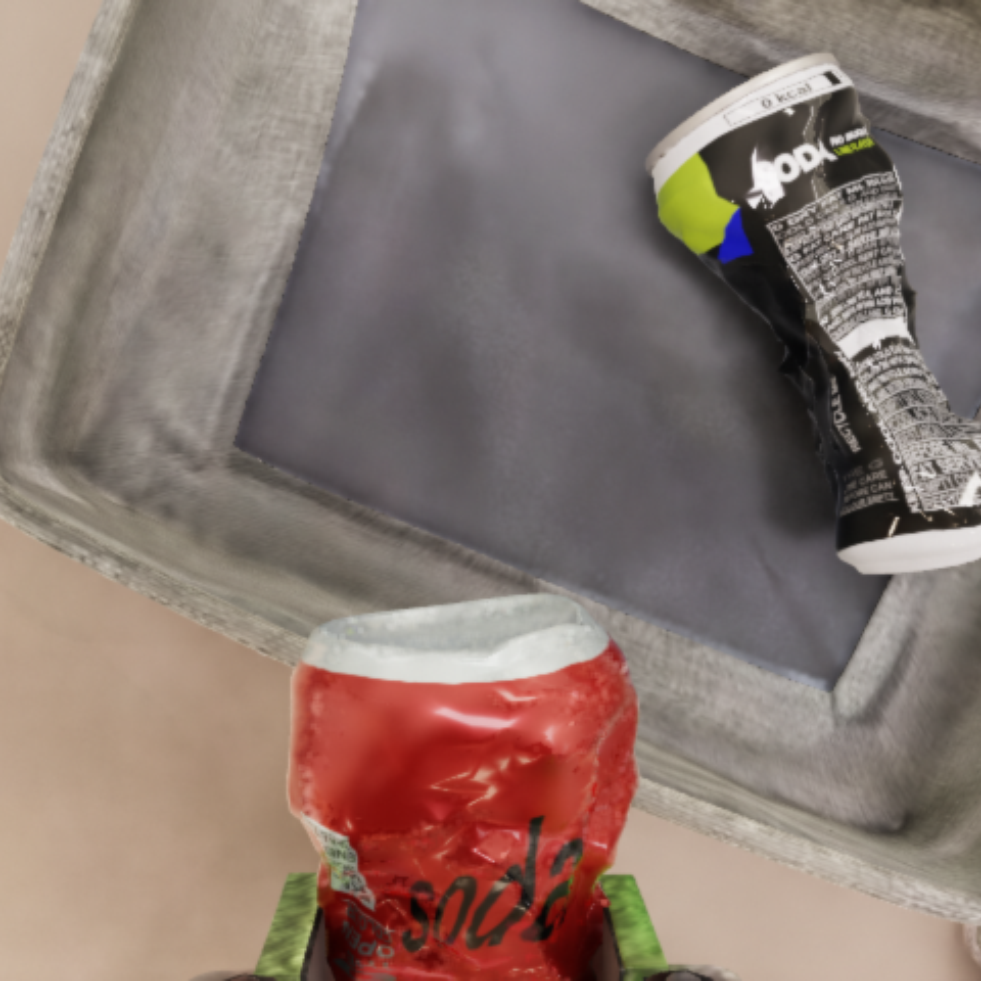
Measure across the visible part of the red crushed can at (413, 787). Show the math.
Physical size ≈ 5.5 cm
Opposite edges: (286, 787), (639, 787)
Apparent size = 639 - 286 = 353 px
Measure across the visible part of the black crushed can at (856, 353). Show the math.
Physical size ≈ 12.8 cm
Opposite edges: (727, 94), (962, 564)
Apparent size = √((962 - 727)² + (564 - 94)²) = 525 px
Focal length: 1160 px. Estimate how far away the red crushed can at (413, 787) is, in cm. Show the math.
Depth = focal length × physical size / apparent size = 1160 × 5.5 / 353 = 18.1 cm
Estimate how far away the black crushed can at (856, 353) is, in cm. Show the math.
Depth = focal length × physical size / apparent size = 1160 × 12.8 / 525 = 28.3 cm
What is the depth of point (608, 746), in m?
0.176
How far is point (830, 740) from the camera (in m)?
0.344
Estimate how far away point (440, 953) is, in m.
0.181
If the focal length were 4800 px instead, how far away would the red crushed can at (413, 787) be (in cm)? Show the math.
Depth = focal length × physical size / apparent size = 4800 × 5.5 / 353 = 74.8 cm
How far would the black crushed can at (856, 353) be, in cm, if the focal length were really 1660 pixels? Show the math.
Depth = focal length × physical size / apparent size = 1660 × 12.8 / 525 = 40.5 cm
